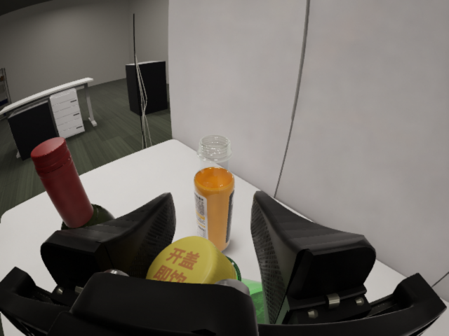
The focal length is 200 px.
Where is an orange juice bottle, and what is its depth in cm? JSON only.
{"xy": [217, 220], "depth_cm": 25.9}
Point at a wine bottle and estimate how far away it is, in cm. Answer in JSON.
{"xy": [62, 194], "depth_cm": 10.8}
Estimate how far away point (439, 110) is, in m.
0.143
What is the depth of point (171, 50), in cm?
48.5
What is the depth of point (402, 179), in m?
0.214
